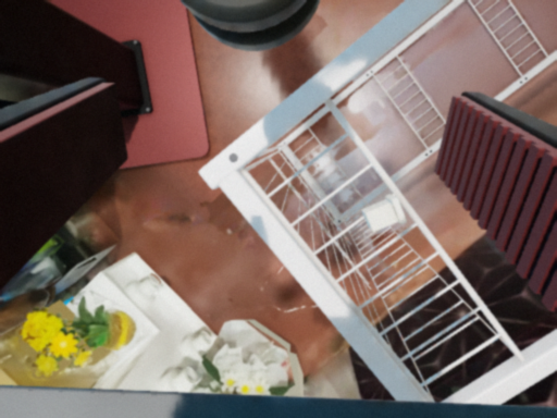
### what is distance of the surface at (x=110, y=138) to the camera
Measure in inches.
3.9 in.

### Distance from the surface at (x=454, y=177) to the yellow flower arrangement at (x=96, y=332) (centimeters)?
96.5 cm.

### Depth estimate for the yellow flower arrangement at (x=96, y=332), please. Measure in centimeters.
89.2 cm.

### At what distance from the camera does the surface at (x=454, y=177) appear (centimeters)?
9.7 cm.

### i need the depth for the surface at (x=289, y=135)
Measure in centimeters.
107.4 cm.

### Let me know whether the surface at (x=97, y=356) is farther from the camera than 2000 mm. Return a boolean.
False

